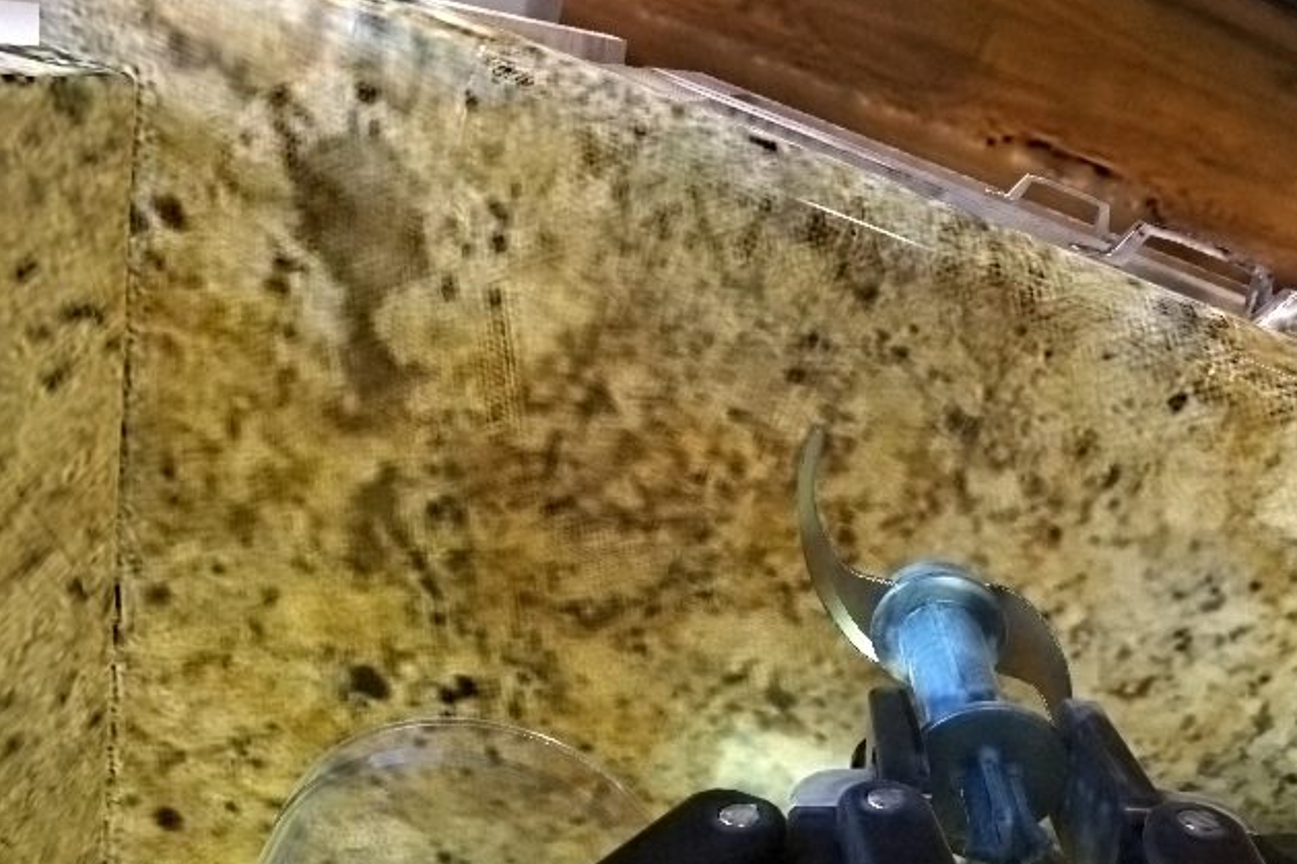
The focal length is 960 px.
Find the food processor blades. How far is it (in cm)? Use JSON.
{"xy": [947, 636], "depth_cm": 18.2}
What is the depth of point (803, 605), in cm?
27.3
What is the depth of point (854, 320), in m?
0.238
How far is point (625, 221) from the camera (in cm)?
23.0
